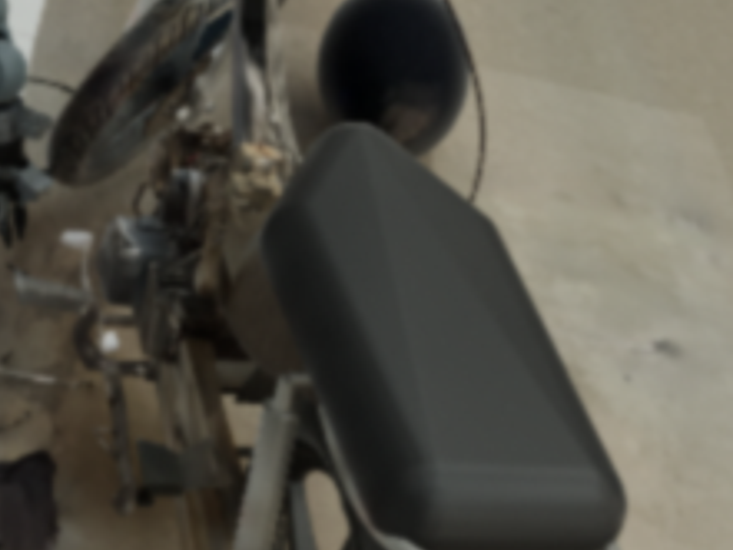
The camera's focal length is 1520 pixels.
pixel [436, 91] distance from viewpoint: 2.73 metres
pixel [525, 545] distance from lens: 1.20 metres
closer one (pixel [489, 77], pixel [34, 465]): Pixel [34, 465]
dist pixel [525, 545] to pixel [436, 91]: 1.62 metres
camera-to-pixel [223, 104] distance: 3.03 metres
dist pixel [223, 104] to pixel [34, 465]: 1.20 metres
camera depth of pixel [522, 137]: 3.27 metres
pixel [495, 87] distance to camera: 3.41 metres
